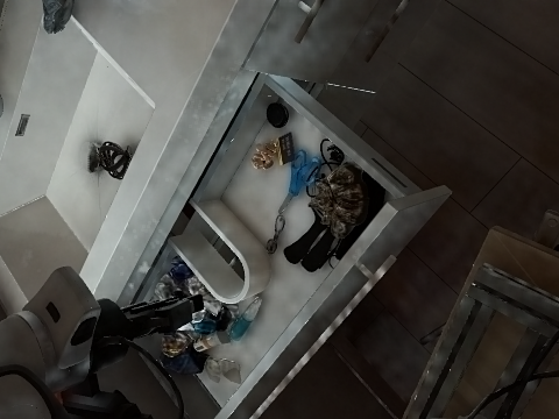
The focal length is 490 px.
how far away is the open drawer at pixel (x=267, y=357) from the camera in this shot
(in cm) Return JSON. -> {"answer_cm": 74.1}
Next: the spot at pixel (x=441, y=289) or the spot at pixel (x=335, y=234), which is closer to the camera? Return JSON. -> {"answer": "spot at pixel (x=335, y=234)"}
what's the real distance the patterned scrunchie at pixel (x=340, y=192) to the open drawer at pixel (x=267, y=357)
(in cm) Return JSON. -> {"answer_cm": 28.0}
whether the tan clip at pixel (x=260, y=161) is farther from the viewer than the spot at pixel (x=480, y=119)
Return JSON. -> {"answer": false}
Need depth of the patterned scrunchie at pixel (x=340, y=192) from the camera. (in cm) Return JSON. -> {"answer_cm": 77.5}
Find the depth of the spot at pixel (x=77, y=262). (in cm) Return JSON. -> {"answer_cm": 105.9}
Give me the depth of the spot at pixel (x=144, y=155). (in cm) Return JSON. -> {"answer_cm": 73.7}
